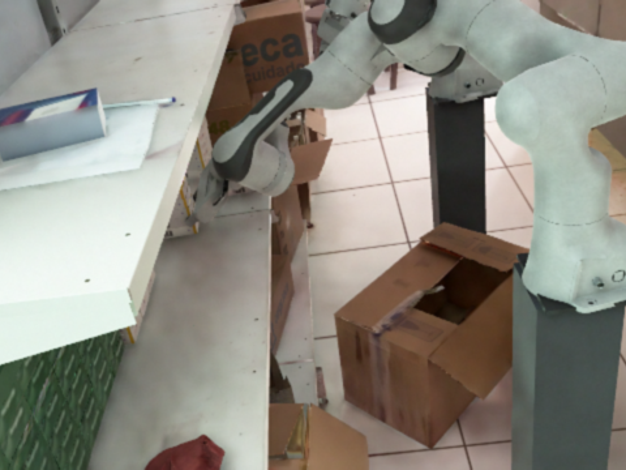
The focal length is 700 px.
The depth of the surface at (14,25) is 118.8 centimetres.
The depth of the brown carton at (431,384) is 160.9 centimetres.
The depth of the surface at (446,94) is 196.1 centimetres.
